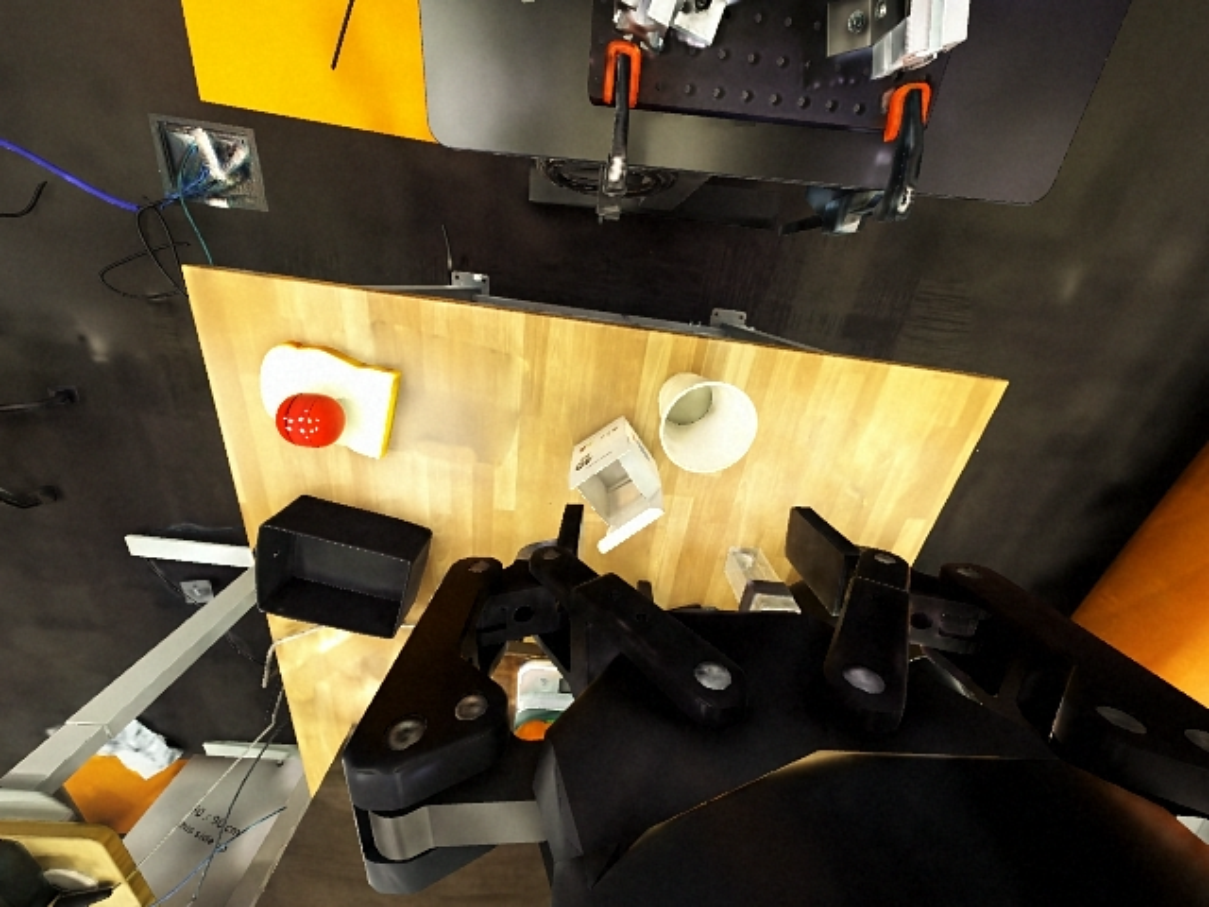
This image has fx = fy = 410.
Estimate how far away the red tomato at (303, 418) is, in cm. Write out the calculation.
Real size ≈ 5.2 cm
Endpoints: (302, 445), (305, 393)
Size in the image = √((305 - 302)² + (445 - 393)²) = 52 px
Distance = focal length · real size / size in the image = 410 · 5.2 / 52 = 41.0 cm
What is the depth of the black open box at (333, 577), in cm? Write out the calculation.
Real size ≈ 15.5 cm
Endpoints: (322, 625), (352, 506)
Size in the image = √((352 - 322)² + (625 - 506)²) = 123 px
Distance = focal length · real size / size in the image = 410 · 15.5 / 123 = 51.7 cm
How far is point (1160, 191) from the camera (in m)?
1.04
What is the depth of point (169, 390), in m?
1.16
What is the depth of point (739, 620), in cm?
9.2
